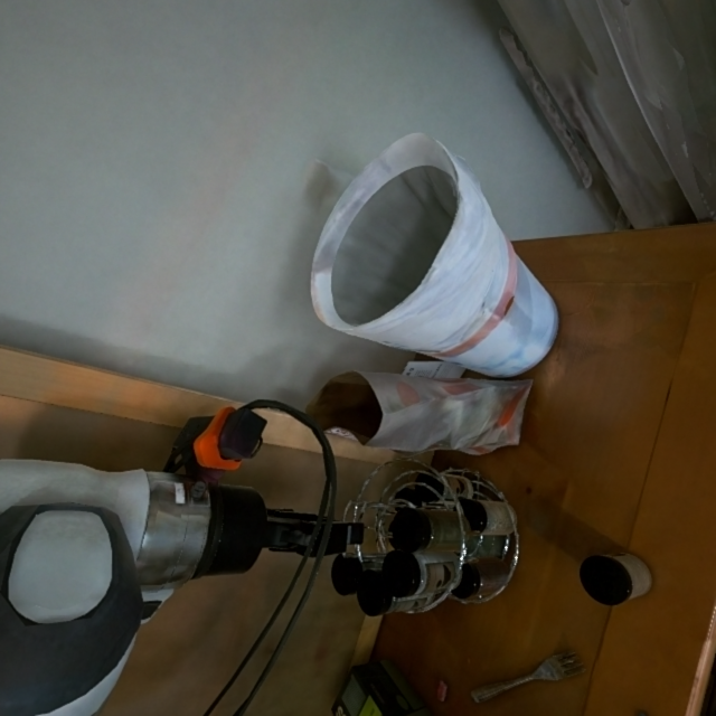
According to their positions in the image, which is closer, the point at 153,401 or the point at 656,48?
the point at 153,401

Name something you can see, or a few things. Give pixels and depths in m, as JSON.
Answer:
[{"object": "wire spice rack", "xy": [498, 545], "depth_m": 0.562}, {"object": "crumpled bag", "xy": [371, 396], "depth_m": 0.606}, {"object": "silver fork", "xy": [555, 667], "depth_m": 0.480}, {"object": "bin", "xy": [444, 266], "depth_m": 0.369}, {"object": "spice jar", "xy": [445, 528], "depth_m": 0.425}]

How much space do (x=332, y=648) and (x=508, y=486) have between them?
38.0cm

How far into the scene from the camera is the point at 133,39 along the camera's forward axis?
469 mm

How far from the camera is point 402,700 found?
0.578 meters

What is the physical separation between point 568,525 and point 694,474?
0.153 m

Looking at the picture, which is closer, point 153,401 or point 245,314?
point 153,401

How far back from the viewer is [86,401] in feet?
1.299

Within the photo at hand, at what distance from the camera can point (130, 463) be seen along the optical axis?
42.7cm

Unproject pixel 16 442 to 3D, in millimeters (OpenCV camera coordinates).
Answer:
(-322, 80, 370)

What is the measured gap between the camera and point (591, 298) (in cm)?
57.4

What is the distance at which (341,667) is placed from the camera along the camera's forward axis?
0.641 m

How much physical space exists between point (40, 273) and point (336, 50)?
54.6 cm

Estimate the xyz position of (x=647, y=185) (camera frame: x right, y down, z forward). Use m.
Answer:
(0.798, -0.477, 1.084)

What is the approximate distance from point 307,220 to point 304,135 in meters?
0.128

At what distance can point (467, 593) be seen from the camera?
18.81 inches

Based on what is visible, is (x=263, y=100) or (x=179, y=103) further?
(x=263, y=100)

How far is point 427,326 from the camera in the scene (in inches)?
17.03
